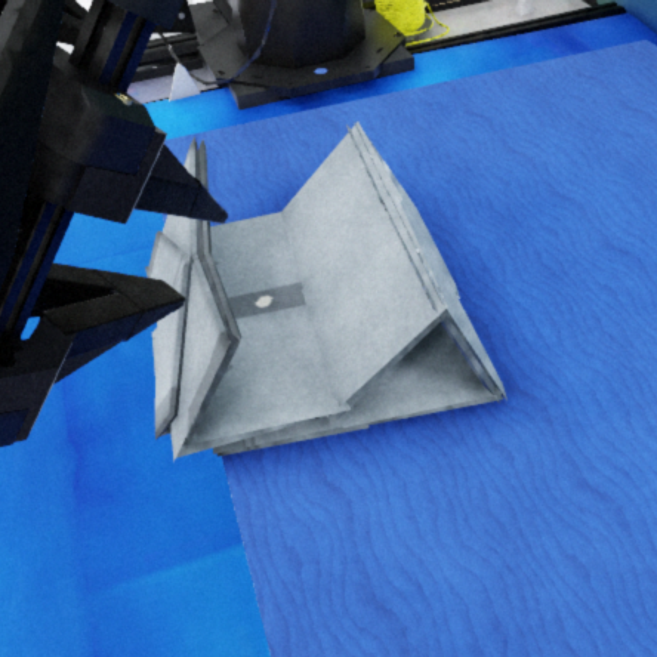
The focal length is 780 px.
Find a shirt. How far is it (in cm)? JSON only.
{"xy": [243, 360], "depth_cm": 38.5}
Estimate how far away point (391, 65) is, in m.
0.778
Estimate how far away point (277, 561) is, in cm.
32.7
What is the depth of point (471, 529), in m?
0.331
